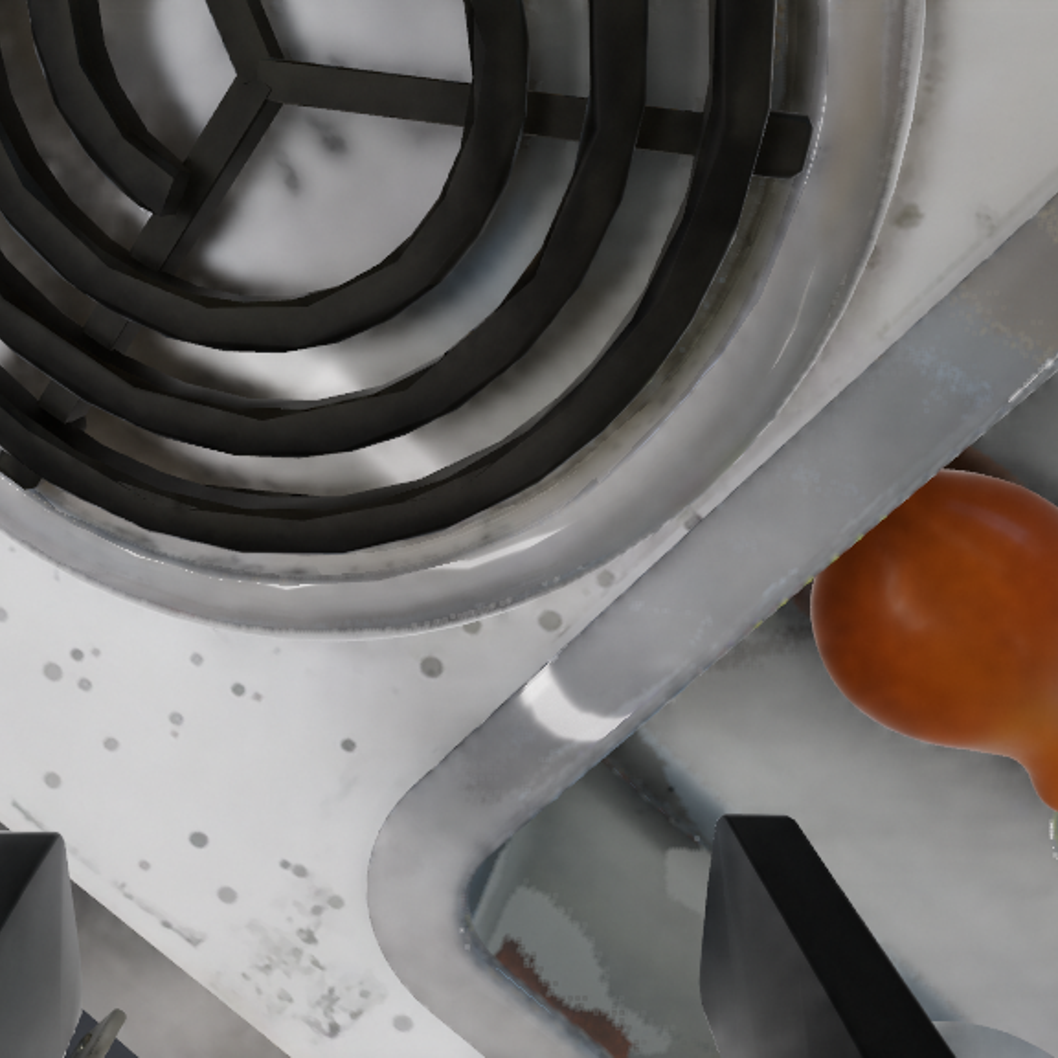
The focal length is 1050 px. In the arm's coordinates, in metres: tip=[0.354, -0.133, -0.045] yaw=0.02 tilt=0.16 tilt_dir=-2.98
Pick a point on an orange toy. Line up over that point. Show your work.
Orange toy: pixel (900, 612)
Spot straight below the gripper: (433, 720)
Gap right in the image ≈ 0.069 m
Gap up in the image ≈ 0.007 m
Image right, in the arm's axes = (cos(yaw), sin(yaw)) = (cos(0.02), sin(0.02)) = (1.000, 0.020)
Image up, in the arm's axes = (-sin(yaw), cos(yaw)) = (-0.020, 1.000)
Move = gap right × image right + gap up × image up = 0.069 × (1.000, 0.020) + 0.007 × (-0.020, 1.000) = (0.069, 0.008) m
New position = tip + move = (0.354, -0.133) + (0.069, 0.008) = (0.423, -0.125) m
Length of the move = √(0.069² + 0.008²) = 0.069 m
Lined up before moving (within 0.02 m)? 0.069 ≥ 0.02, so no
